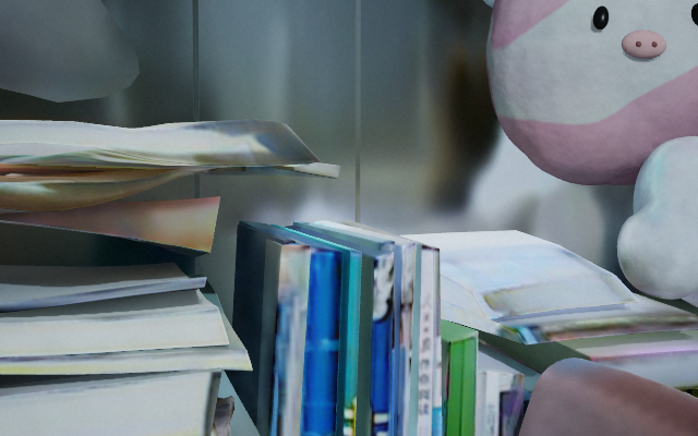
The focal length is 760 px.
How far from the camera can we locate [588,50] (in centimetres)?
43.0

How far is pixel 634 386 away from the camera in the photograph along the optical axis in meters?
0.265

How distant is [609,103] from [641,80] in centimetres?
2.1

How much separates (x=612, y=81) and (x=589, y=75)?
0.013 meters

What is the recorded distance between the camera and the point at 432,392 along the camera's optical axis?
0.957 ft

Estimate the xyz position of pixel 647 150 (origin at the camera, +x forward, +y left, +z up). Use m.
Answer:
(0.437, -0.170, 0.038)

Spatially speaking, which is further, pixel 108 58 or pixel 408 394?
pixel 108 58

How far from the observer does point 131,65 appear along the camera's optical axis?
14.42 inches

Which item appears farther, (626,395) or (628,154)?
(628,154)

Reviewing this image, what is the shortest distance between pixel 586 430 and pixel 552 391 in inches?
1.15

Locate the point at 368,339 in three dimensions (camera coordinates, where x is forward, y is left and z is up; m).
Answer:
(0.273, -0.007, -0.043)

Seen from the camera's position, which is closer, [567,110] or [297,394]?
[297,394]

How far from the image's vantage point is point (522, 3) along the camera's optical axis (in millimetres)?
461

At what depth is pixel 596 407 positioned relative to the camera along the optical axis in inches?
10.63

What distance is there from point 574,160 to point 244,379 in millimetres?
225

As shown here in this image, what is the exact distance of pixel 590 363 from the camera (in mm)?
301

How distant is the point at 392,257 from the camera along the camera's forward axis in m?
0.270
